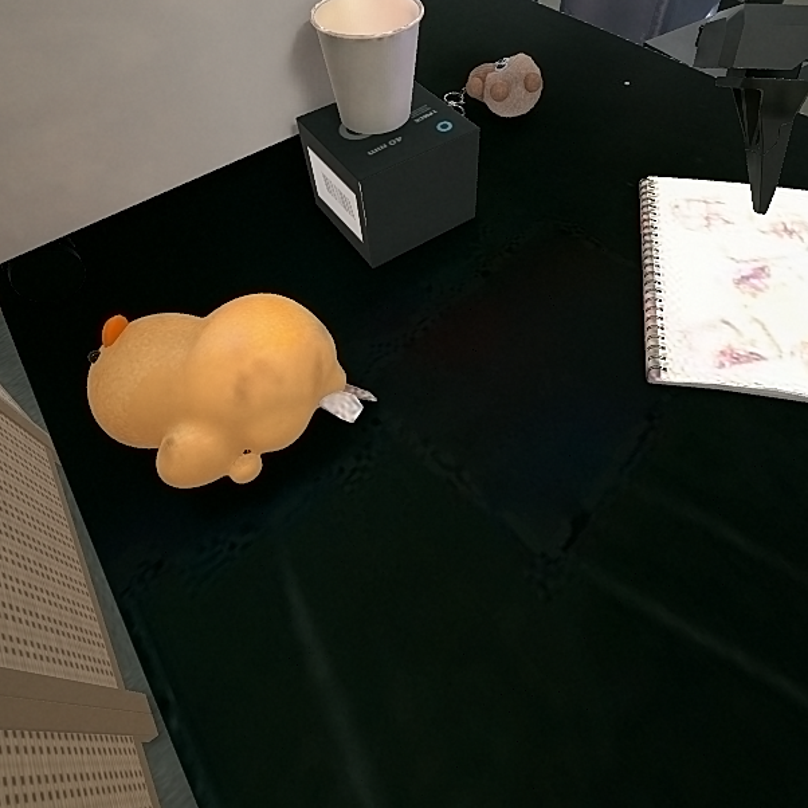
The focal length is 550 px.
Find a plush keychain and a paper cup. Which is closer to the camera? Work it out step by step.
Plush keychain: at (508, 85), depth: about 52.6 cm
Paper cup: at (363, 46), depth: about 35.1 cm
Compare the depths: 35.1 < 52.6
Closer to the camera: paper cup
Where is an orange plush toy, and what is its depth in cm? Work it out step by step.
Pixel: (232, 400)
Opposite edges: (92, 413), (344, 373)
Span in pixels = sqrt((344 - 92)^2 + (413 - 373)^2) = 255 px
Real span: about 14.4 cm
Distance from the camera = focal length * real span / span in pixels = 550 * 14.4 / 255 = 31.1 cm
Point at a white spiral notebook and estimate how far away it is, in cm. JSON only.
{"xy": [784, 326], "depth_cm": 38.1}
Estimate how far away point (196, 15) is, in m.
0.360
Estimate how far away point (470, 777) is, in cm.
25.0
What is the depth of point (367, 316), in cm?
41.8
